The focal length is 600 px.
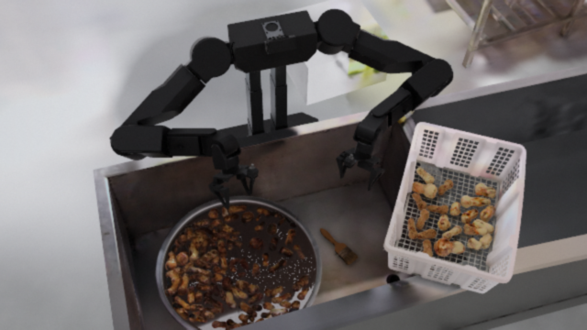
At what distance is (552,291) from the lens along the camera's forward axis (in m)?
2.08

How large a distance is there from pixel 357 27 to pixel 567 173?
45.29 inches

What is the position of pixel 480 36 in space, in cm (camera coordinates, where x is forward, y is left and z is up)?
(324.4, -100.2, 69.2)

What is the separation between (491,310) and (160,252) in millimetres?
1149

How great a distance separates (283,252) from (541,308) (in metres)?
0.97

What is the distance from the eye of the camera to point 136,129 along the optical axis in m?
1.82

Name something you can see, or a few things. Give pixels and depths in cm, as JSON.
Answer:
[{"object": "metal rack", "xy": [478, 35], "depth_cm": 323.1}, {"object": "wooden handled brush", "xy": [341, 252], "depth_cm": 221.9}, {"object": "white plastic basket", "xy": [487, 151], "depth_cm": 186.4}, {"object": "blotchy elongated food", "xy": [475, 230], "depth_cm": 180.0}]

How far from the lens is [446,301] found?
1.87 meters

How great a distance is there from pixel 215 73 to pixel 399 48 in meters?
0.60

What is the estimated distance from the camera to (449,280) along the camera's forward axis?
1.71 metres

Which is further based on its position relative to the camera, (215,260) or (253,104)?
(253,104)

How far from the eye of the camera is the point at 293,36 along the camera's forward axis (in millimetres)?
1788

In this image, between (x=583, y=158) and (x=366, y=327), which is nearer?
(x=366, y=327)

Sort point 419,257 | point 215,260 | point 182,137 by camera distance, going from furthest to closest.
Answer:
point 215,260 → point 182,137 → point 419,257

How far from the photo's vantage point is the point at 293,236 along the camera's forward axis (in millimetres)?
2116

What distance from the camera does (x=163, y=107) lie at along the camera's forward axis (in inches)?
72.46

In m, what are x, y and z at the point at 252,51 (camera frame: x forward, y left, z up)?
(1.846, 0.125, 0.346)

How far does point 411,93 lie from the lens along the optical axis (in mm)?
1909
